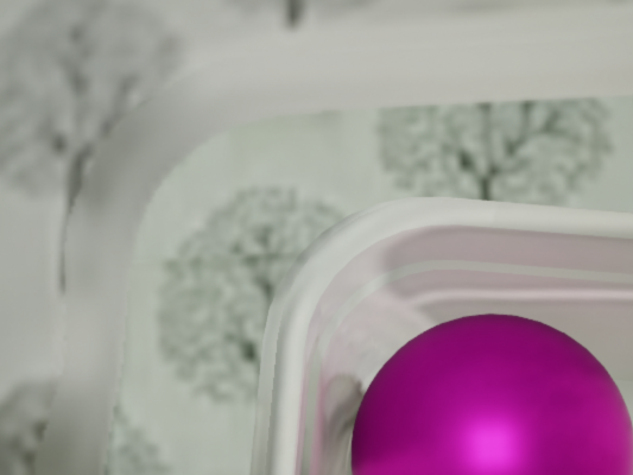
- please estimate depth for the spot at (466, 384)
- The spot at (466, 384) sits about 53.2 cm away.
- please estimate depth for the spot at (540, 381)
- The spot at (540, 381) sits about 53.3 cm away.
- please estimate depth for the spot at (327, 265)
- The spot at (327, 265) sits about 52.3 cm away.
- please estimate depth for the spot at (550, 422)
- The spot at (550, 422) sits about 53.0 cm away.
